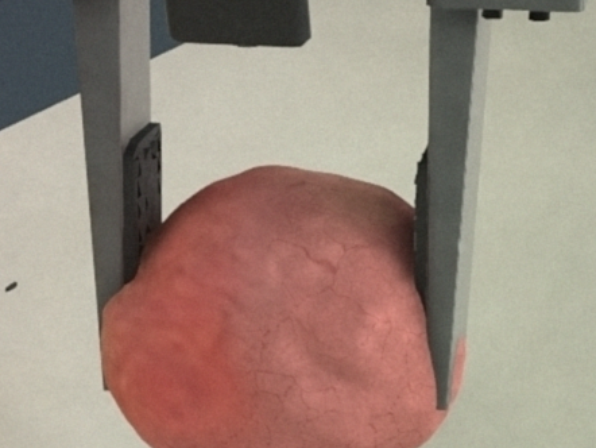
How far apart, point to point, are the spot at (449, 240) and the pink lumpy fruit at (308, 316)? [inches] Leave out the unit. 1.1
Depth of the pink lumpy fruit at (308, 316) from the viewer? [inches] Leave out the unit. 23.1
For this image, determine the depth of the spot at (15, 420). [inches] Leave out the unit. 27.6
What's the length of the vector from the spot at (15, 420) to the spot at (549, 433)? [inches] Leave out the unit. 4.3
